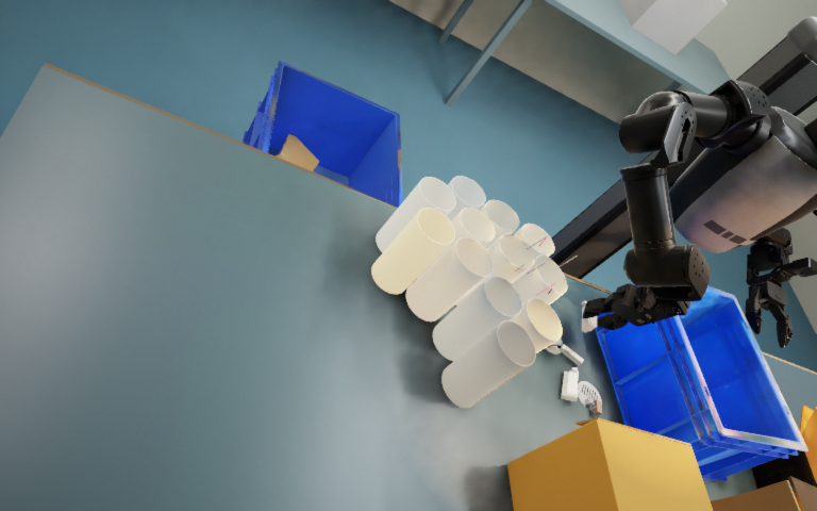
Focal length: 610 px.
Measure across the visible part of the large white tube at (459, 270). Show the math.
Physical size ≈ 19.8 cm
Edge pixels: (414, 313), (485, 247)
Apparent size = √((485 - 414)² + (313 - 247)²) = 97 px
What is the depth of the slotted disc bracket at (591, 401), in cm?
139.7
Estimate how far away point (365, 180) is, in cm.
199.5
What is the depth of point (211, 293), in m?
1.024
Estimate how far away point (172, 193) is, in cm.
109.8
